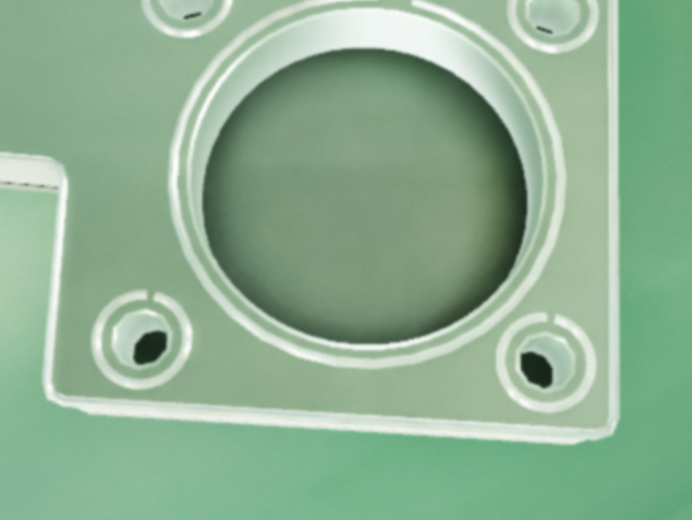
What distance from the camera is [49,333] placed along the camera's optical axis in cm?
8.2

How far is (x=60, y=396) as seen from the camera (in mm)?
81

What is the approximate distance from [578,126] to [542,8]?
0.013 meters

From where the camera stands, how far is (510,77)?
8.8 cm

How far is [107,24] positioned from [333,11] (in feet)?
0.064

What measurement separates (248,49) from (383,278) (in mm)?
23

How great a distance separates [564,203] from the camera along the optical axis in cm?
8.5

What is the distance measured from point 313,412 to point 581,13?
1.63 inches

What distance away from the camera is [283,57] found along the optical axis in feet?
0.305

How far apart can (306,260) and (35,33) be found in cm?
3.0

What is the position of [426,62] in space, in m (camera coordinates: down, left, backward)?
(-0.018, -0.007, -0.096)

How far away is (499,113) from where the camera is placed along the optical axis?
0.094 meters

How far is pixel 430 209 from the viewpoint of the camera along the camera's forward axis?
92 mm

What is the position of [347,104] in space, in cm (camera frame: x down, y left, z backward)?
(-1.4, 0.0, -9.5)

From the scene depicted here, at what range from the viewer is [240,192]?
0.303 feet

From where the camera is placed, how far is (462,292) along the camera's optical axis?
0.296ft

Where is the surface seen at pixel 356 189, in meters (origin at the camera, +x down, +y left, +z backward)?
(-0.006, -0.001, -0.093)
